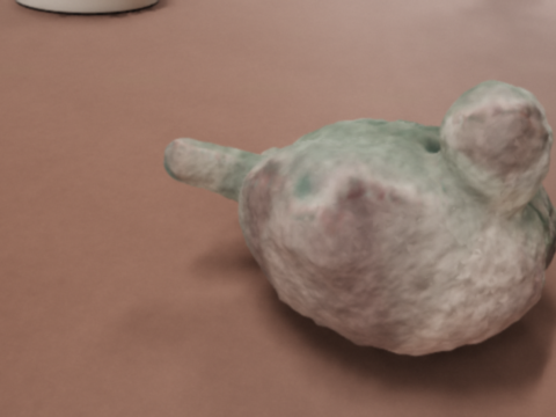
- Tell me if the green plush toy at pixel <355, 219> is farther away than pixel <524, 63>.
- nope
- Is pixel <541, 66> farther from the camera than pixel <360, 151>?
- yep
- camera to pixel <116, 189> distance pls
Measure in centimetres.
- about 25.7cm
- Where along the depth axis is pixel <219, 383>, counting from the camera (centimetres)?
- about 16.9cm
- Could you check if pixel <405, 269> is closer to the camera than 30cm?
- yep
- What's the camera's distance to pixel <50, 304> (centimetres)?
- about 19.5cm
